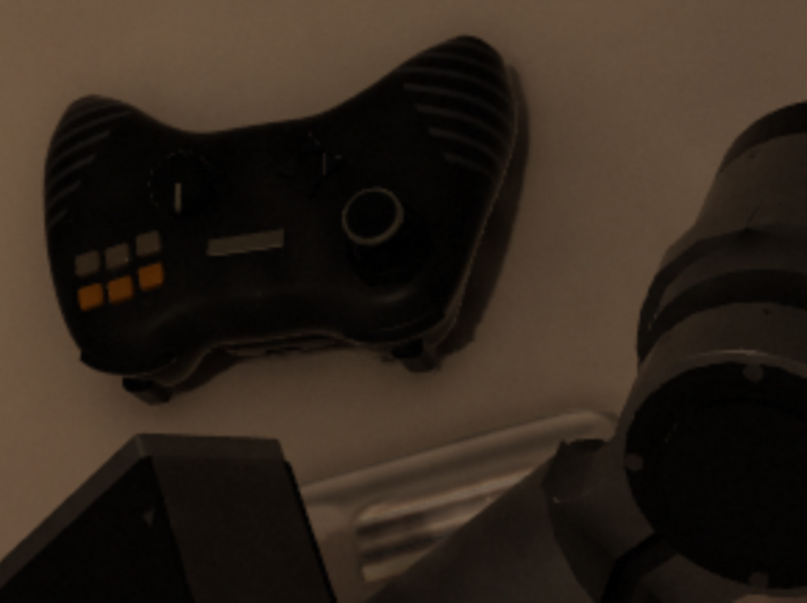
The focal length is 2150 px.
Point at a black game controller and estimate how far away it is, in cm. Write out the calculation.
Position in the image: (151, 304)
Opposite edges: (50, 266), (497, 195)
Span in the image = sqrt((497 - 50)**2 + (266 - 195)**2) = 453 px
True span ~ 13.9 cm
Depth = focal length * true span / span in the image = 2150 * 13.9 / 453 = 66.0 cm
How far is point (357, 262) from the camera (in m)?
0.625
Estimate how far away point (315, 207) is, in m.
0.638
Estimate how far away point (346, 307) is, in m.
0.624
